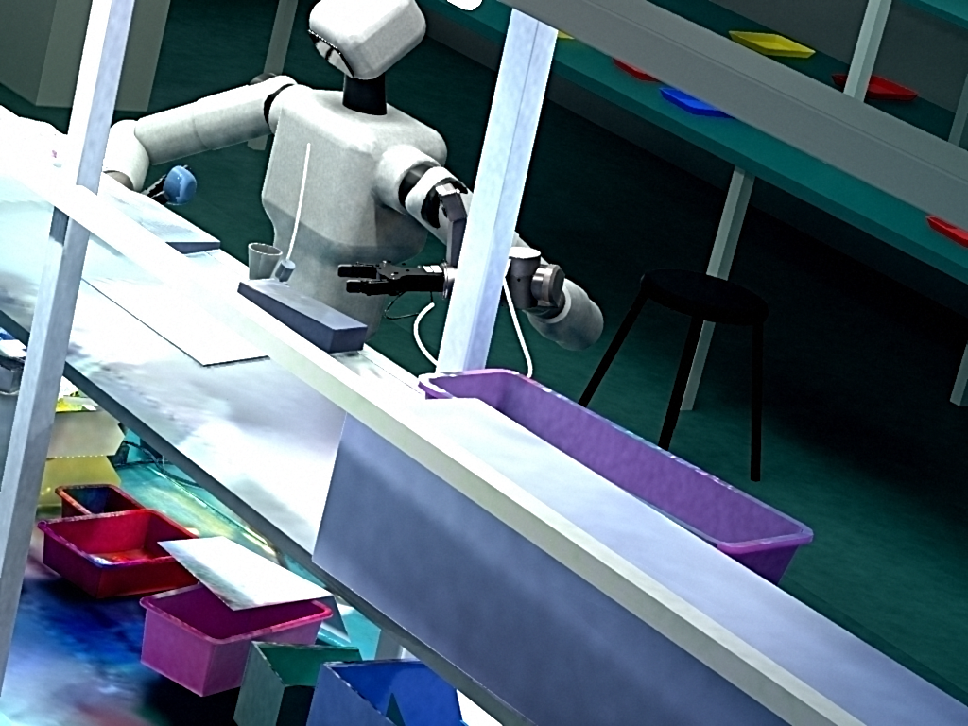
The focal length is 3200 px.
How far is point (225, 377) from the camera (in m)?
3.975
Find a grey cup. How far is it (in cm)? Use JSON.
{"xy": [263, 257], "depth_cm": 436.8}
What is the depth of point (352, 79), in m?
5.154
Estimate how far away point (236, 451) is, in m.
3.729
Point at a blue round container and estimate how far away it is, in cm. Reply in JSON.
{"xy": [180, 192], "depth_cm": 500.4}
